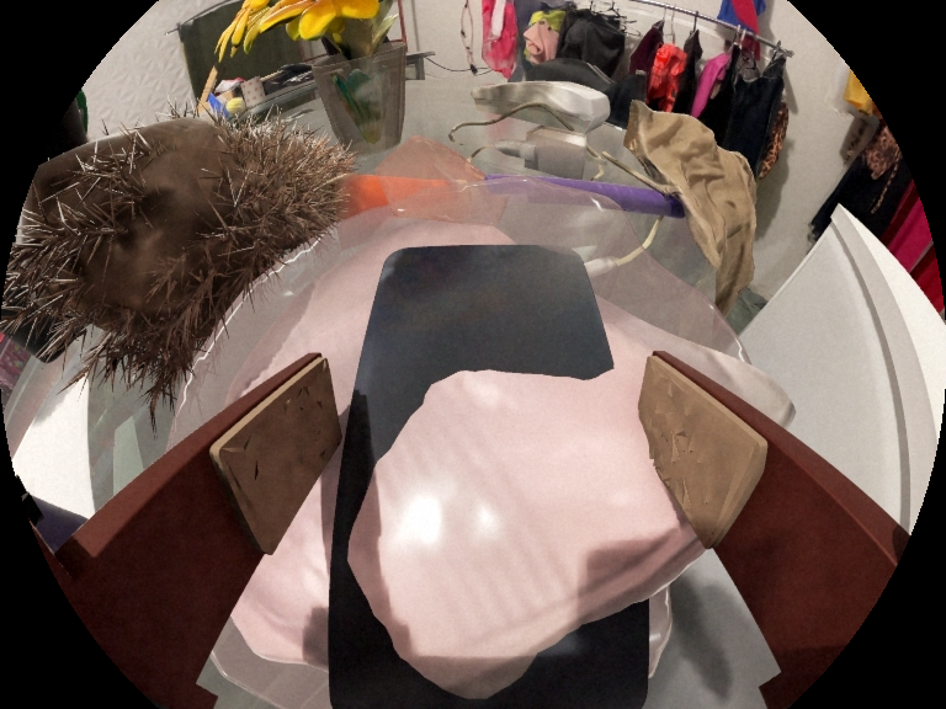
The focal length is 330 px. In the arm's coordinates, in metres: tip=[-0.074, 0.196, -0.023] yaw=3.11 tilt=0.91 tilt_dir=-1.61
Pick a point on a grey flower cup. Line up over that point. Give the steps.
Grey flower cup: at (391, 128)
Where the gripper would land: (488, 409)
Offset right in the image: about -0.076 m
Offset up in the image: about 0.256 m
Image right, in the arm's axes = (cos(yaw), sin(yaw)) = (cos(3.11), sin(3.11)) = (-1.000, 0.032)
Image up, in the arm's axes = (-sin(yaw), cos(yaw)) = (-0.032, -1.000)
Move = offset right * image right + offset up * image up = -0.076 * (-1.000, 0.032) + 0.256 * (-0.032, -1.000) = (0.068, -0.258) m
Target = tip + move = (-0.074, 0.196) + (0.068, -0.258) = (-0.006, -0.062) m
Length of the move = sqrt(0.068^2 + (-0.258)^2) = 0.267 m
Lined up before the move (within 0.02 m)? 0.267 >= 0.02, so no
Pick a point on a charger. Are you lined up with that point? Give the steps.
Charger: at (548, 155)
Where the gripper would land: (488, 409)
Offset right in the image: about 0.050 m
Offset up in the image: about 0.203 m
Image right, in the arm's axes = (cos(yaw), sin(yaw)) = (cos(3.11), sin(3.11)) = (-1.000, 0.032)
Image up, in the arm's axes = (-sin(yaw), cos(yaw)) = (-0.032, -1.000)
Move = offset right * image right + offset up * image up = 0.050 * (-1.000, 0.032) + 0.203 * (-0.032, -1.000) = (-0.056, -0.201) m
Target = tip + move = (-0.074, 0.196) + (-0.056, -0.201) = (-0.130, -0.005) m
Length of the move = sqrt((-0.056)^2 + (-0.201)^2) = 0.209 m
Lined up (within 0.02 m)? 0.209 >= 0.02, so no
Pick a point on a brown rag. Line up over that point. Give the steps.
Brown rag: at (699, 184)
Where the gripper would land: (488, 409)
Offset right in the image: about 0.144 m
Offset up in the image: about 0.153 m
Image right, in the arm's axes = (cos(yaw), sin(yaw)) = (cos(3.11), sin(3.11)) = (-1.000, 0.032)
Image up, in the arm's axes = (-sin(yaw), cos(yaw)) = (-0.032, -1.000)
Move = offset right * image right + offset up * image up = 0.144 * (-1.000, 0.032) + 0.153 * (-0.032, -1.000) = (-0.149, -0.148) m
Target = tip + move = (-0.074, 0.196) + (-0.149, -0.148) = (-0.223, 0.048) m
Length of the move = sqrt((-0.149)^2 + (-0.148)^2) = 0.210 m
Lined up before the move (within 0.02 m)? 0.210 >= 0.02, so no
